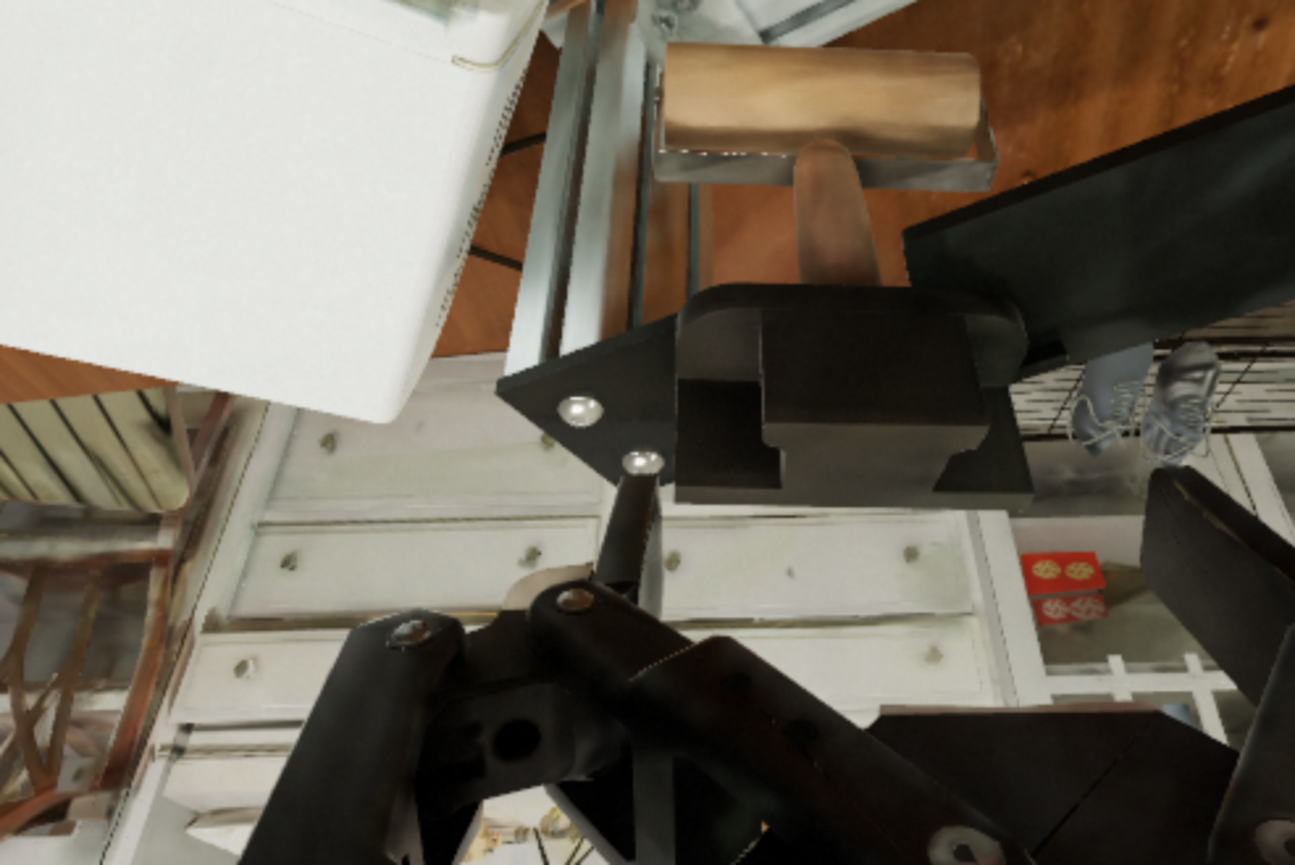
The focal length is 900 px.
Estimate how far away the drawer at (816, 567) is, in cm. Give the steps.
Physical span ≈ 18.7 cm
Edges: (815, 518), (818, 617)
Span in the image = √((818 - 815)² + (617 - 518)²) = 99 px
Distance = focal length × physical span / span in the image = 900 × 18.7 / 99 = 170.0 cm
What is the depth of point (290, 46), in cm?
26.0
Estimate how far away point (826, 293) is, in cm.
25.1
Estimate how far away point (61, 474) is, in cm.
145.7
